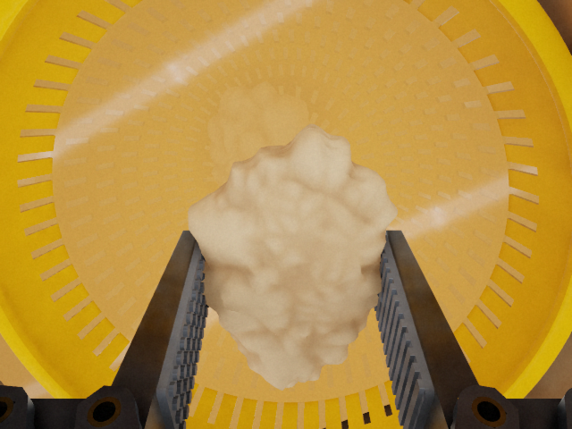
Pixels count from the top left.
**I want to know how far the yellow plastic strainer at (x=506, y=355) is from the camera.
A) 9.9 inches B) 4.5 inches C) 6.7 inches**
C)

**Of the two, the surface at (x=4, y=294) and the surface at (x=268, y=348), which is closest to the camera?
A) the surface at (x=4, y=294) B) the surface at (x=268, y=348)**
B)

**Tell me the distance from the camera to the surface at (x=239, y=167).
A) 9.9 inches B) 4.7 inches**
B)

